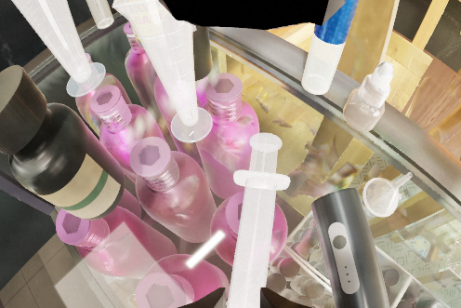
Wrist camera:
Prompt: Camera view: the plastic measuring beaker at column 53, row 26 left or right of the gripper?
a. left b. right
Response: a

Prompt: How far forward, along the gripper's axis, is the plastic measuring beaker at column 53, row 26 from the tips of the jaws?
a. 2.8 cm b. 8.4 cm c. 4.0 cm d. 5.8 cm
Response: c

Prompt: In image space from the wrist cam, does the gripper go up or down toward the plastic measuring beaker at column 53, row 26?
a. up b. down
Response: a

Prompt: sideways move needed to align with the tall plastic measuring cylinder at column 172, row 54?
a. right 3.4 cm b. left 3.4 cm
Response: b

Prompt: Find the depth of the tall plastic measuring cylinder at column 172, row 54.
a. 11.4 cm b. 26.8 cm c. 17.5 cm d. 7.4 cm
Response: a

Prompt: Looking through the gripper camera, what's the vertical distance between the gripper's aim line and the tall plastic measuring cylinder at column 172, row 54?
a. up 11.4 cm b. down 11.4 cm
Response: a

